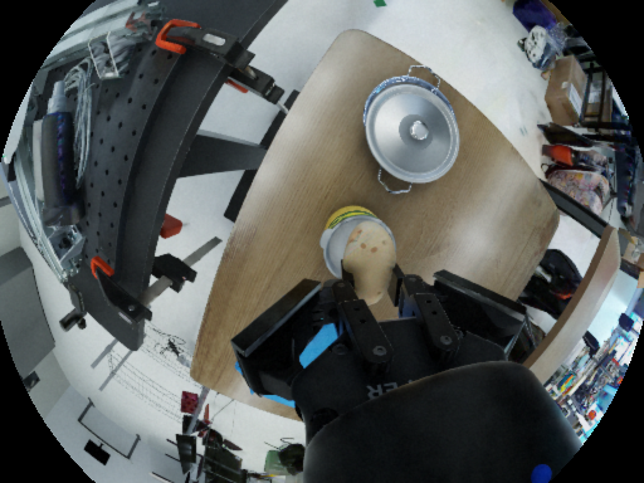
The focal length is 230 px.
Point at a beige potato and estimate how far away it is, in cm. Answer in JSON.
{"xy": [372, 279], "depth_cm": 13.9}
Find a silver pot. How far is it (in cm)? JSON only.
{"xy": [427, 84], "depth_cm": 16.9}
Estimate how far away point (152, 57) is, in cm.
11.5
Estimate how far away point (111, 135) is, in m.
0.137
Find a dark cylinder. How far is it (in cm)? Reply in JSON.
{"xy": [69, 204], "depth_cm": 13.3}
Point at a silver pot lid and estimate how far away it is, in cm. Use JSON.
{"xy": [421, 130], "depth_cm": 17.4}
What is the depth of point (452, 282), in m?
0.108
